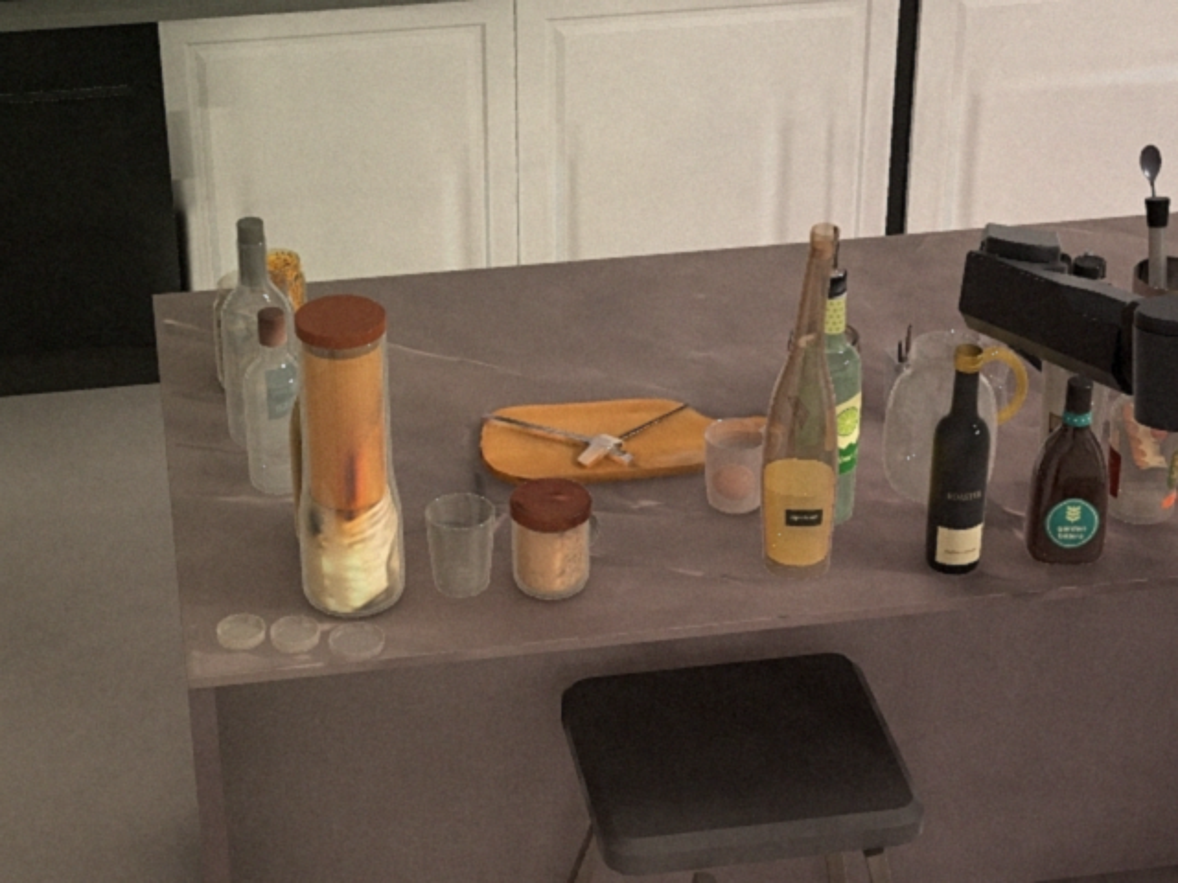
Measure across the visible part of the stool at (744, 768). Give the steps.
True size ≈ 41.2 cm
Opposite edges: (574, 768), (907, 768)
Size in the image = 907 - 574 = 333 px
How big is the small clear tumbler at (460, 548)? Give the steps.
True size ≈ 11.6 cm
Opposite edges: (460, 493), (460, 597)
Size in the image = 597 - 493 = 104 px
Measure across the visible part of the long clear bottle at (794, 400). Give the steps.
True size ≈ 7.1 cm
Opposite edges: (769, 400), (835, 401)
Size in the image = √((835 - 769)² + (401 - 400)²) = 66 px
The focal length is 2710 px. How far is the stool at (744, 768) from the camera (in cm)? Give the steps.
Depth = focal length × true size / size in the image = 2710 × 41.2 / 333 = 335.3 cm
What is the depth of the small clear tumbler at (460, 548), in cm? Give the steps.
Depth = focal length × true size / size in the image = 2710 × 11.6 / 104 = 302.3 cm
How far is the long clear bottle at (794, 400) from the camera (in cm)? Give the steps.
Depth = focal length × true size / size in the image = 2710 × 7.1 / 66 = 291.5 cm
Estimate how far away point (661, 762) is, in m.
3.350
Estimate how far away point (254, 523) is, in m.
3.116
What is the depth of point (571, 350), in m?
3.475
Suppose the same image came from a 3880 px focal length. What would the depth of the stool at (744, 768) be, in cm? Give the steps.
Depth = focal length × true size / size in the image = 3880 × 41.2 / 333 = 480.0 cm
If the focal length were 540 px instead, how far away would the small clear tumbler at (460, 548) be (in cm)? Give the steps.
Depth = focal length × true size / size in the image = 540 × 11.6 / 104 = 60.2 cm
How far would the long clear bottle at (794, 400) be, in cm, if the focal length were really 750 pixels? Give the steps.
Depth = focal length × true size / size in the image = 750 × 7.1 / 66 = 80.7 cm
